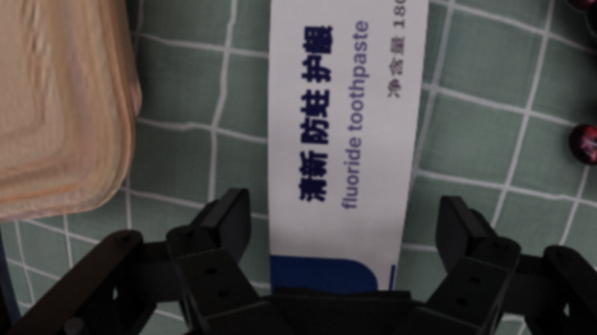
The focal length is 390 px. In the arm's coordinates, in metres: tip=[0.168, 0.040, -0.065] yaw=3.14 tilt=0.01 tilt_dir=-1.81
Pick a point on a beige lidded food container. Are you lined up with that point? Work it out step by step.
Beige lidded food container: at (134, 89)
Where the gripper would land: (344, 204)
Error right in the image: about -0.096 m
Error up in the image: about 0.046 m
Image right, in the arm's axes = (cos(yaw), sin(yaw)) = (cos(3.14), sin(3.14)) = (-1.000, 0.002)
Image up, in the arm's axes = (-sin(yaw), cos(yaw)) = (-0.002, -1.000)
Move = error right * image right + error up * image up = -0.096 * (-1.000, 0.002) + 0.046 * (-0.002, -1.000) = (0.096, -0.046) m
New position = tip + move = (0.168, 0.040) + (0.096, -0.046) = (0.264, -0.006) m
Length of the move = sqrt(0.096^2 + (-0.046)^2) = 0.106 m
Lined up (within 0.02 m)? 0.106 >= 0.02, so no
